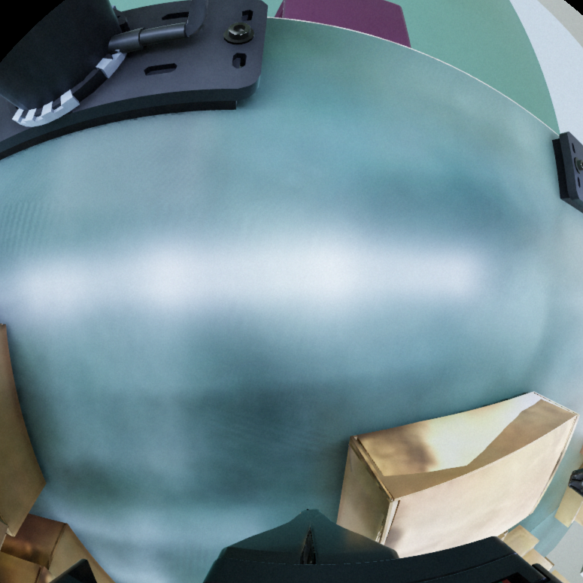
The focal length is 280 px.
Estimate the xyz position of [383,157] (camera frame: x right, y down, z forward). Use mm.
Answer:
(47, -73, 134)

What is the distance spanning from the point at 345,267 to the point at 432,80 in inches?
5.79

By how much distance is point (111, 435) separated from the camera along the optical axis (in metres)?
0.121

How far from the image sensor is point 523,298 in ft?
0.540

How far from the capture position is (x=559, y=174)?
163 millimetres

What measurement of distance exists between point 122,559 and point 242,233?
27.0 cm

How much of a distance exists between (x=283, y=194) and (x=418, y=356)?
116mm

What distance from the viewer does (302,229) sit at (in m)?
0.131

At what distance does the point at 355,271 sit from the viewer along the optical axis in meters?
0.137

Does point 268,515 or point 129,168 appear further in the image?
point 268,515

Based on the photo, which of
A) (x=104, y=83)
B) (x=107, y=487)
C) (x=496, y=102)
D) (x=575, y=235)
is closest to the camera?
(x=104, y=83)

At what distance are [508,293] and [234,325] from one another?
0.185 metres

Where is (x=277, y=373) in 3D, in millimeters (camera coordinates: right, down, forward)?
(-7, 40, 135)

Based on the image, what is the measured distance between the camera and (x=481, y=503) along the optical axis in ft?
0.345

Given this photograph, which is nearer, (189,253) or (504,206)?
(189,253)

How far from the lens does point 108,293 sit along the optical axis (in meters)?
0.117

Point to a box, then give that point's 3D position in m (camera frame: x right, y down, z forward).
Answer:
(568,502), at (0.606, 0.445, 0.262)

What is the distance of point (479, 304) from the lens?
0.508ft
